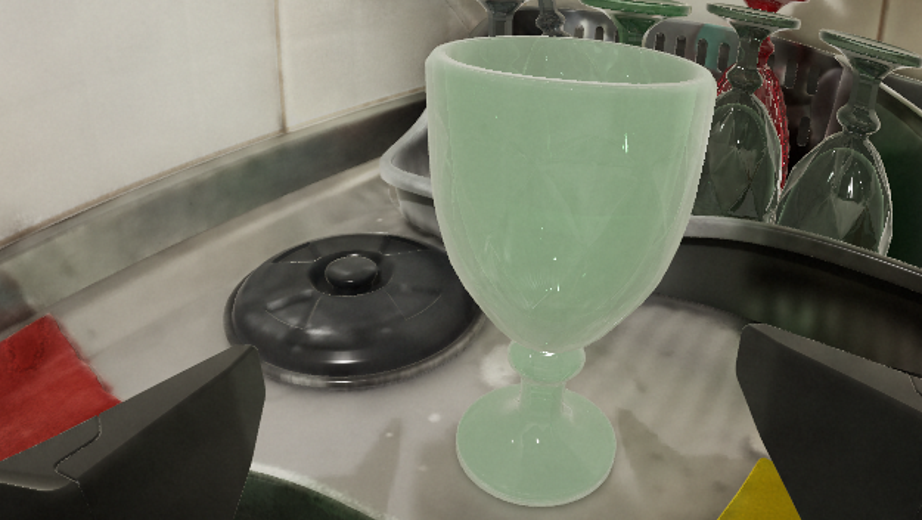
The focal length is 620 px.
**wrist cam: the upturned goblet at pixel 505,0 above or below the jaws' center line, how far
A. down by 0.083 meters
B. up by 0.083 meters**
B.

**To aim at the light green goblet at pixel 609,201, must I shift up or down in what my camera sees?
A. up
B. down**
A.

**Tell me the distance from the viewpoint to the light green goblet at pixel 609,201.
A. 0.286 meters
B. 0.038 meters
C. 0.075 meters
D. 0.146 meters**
D.

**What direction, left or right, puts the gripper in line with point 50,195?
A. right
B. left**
B.

